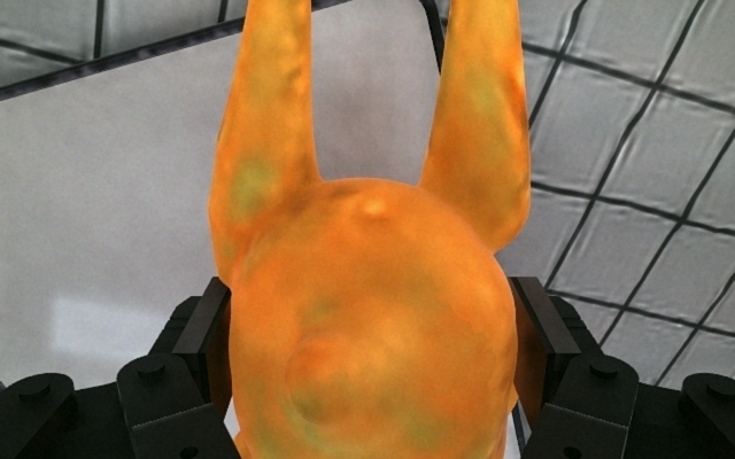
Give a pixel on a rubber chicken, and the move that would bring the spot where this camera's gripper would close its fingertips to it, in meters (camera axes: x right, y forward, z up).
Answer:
(363,373), offset (-0.002, -0.054, -0.003)

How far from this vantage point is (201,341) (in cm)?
12.1

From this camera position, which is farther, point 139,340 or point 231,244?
point 139,340

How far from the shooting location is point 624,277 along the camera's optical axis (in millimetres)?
260

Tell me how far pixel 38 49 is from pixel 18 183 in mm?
51

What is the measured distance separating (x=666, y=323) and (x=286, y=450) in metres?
0.215

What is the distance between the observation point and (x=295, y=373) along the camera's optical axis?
0.329ft

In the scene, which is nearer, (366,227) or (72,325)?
(366,227)

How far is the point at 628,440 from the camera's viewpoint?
0.106 meters

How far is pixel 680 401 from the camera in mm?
106

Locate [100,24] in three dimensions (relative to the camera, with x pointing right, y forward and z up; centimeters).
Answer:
(-8.9, 20.3, 6.9)

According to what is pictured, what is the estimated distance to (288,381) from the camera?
0.332 feet

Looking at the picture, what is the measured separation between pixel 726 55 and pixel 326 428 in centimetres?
19.6

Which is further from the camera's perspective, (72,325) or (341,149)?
(72,325)

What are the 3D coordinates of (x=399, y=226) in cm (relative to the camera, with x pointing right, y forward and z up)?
(0.6, 11.9, 0.1)

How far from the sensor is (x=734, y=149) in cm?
23.1

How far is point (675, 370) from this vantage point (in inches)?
11.32

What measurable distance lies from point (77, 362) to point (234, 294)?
0.178m
